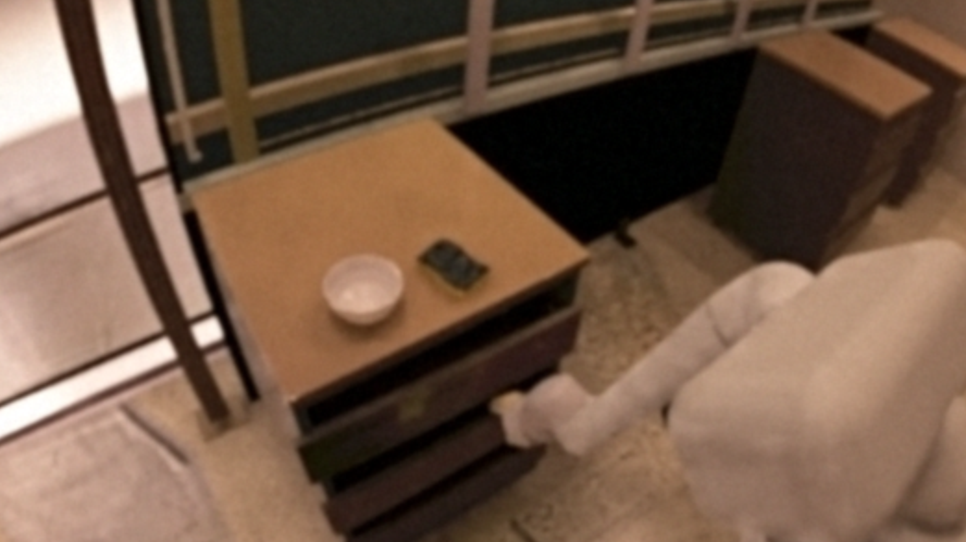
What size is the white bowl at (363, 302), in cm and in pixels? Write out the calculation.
Actual size ≈ 12.2 cm
Edges: (323, 289), (401, 289)
Apparent size = 401 - 323 = 78 px
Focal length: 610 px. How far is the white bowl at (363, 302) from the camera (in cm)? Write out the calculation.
Depth = focal length × actual size / apparent size = 610 × 12.2 / 78 = 95.4 cm
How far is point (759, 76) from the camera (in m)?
2.193
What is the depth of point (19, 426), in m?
1.360
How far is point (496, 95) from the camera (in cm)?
166.3
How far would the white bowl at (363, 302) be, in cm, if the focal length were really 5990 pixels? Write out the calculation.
Depth = focal length × actual size / apparent size = 5990 × 12.2 / 78 = 936.9 cm
